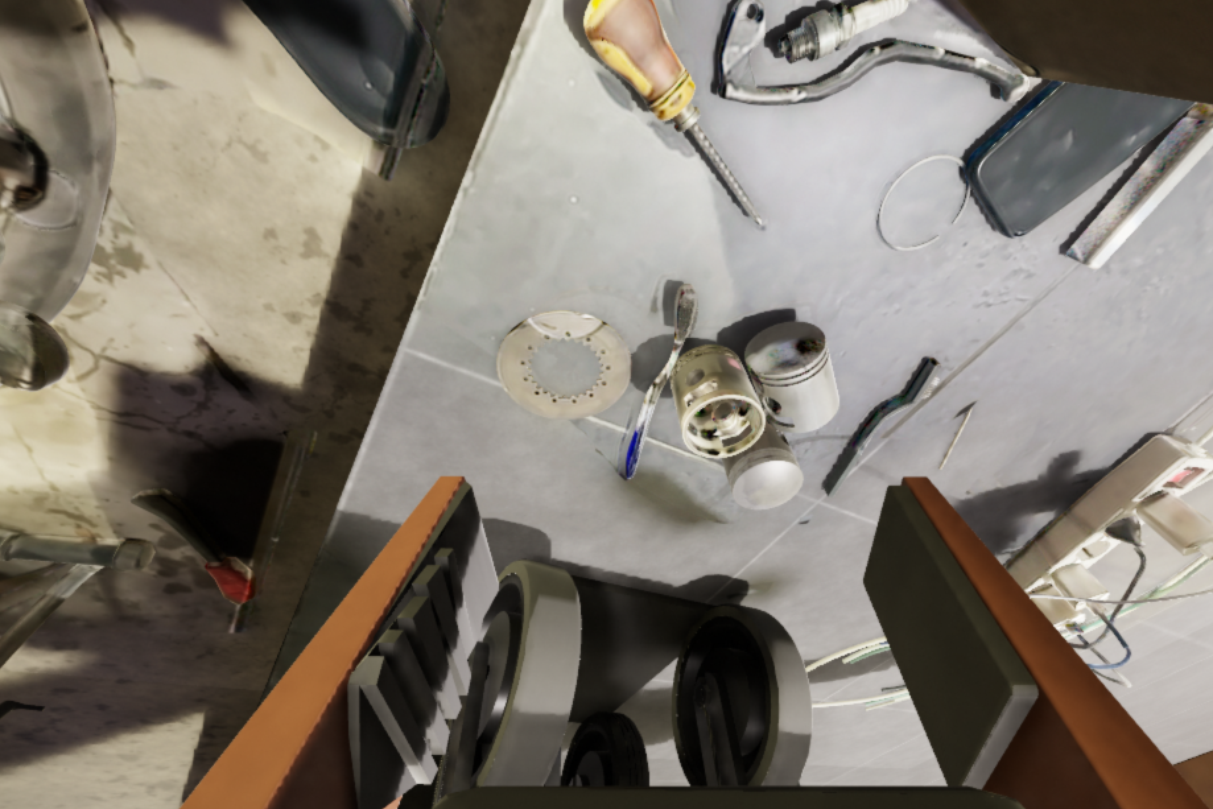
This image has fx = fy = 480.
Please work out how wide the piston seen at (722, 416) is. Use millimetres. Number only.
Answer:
55
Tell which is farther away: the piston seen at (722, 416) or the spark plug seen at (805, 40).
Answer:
piston
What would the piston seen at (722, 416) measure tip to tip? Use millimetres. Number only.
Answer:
81
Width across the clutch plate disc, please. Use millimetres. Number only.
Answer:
97
